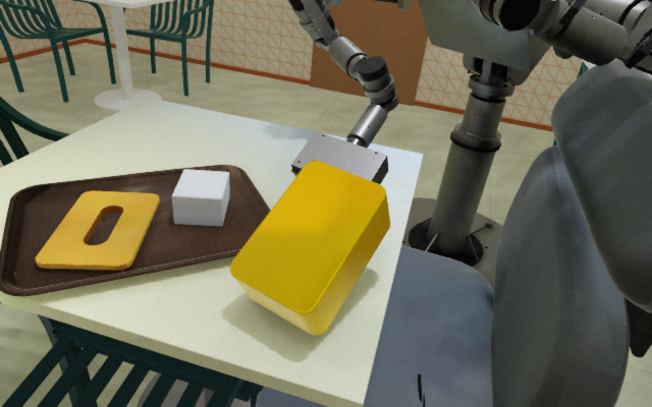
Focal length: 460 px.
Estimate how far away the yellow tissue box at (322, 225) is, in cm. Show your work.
True size ≈ 21.7 cm
Edge pixels: (271, 310), (353, 175)
Size in pixels = √((353 − 271)² + (310 − 175)²) = 158 px
Distance = focal length × true size ÷ size in pixels = 460 × 21.7 ÷ 158 = 63.2 cm
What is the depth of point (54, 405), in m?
0.861
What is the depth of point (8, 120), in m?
1.394
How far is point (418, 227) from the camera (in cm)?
161.2
